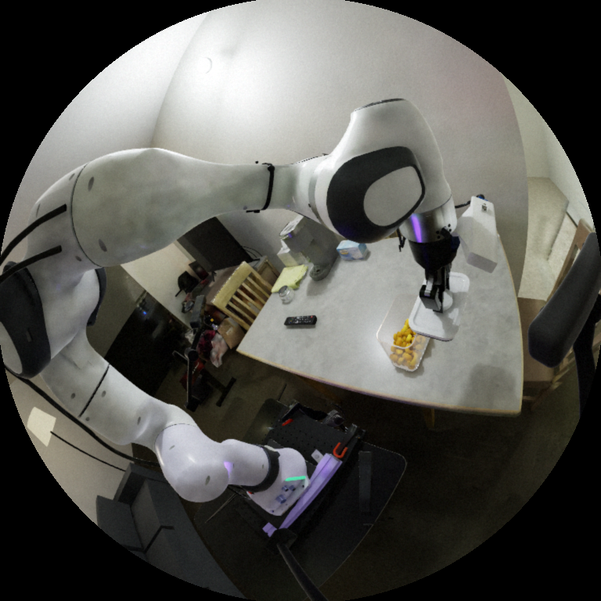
the chair at column 222, row 294 to pixel column 98, row 395 straight line (cm)	133.1
the yellow green cloth at column 292, row 274 to pixel column 130, row 388 straight line (cm)	105.5
pixel column 349, row 232 to the clear container at column 398, row 308 straight line (cm)	44.4
the blue tea box at column 348, row 251 to pixel column 167, row 220 straight line (cm)	92.7
